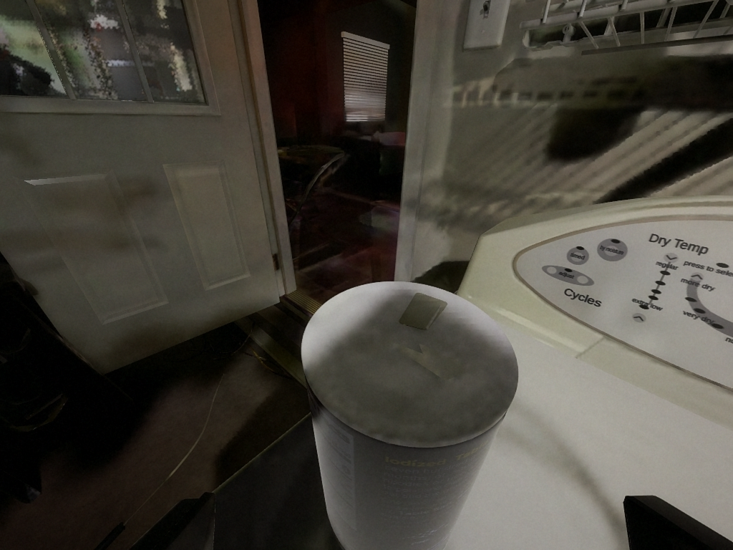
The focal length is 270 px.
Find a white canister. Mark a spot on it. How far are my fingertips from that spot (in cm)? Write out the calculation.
Where the fingertips would meet: pixel (407, 502), depth ≈ 7.1 cm
White canister: pixel (404, 457), depth ≈ 8.2 cm
Ahead = object depth - fingertip depth = 8.2 - 7.1 = 1.1 cm
Right of the fingertips ≈ 0.1 cm
Down from the fingertips ≈ -0.4 cm
Distance = sqrt(ahead^2 + right^2 + down^2) = sqrt(1.1^2 + 0.1^2 + (-0.4)^2) = 1.2 cm
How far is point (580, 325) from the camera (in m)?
0.284
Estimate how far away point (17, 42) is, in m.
0.698
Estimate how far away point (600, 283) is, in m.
0.275
